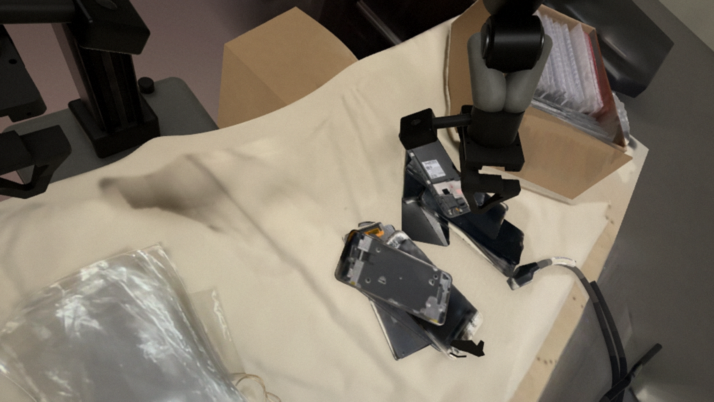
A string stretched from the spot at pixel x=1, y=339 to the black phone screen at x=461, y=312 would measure 45.8 cm.
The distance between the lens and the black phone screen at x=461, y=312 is 49.8 cm.
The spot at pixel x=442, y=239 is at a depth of 55.2 cm.
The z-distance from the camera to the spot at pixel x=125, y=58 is 79.8 cm.
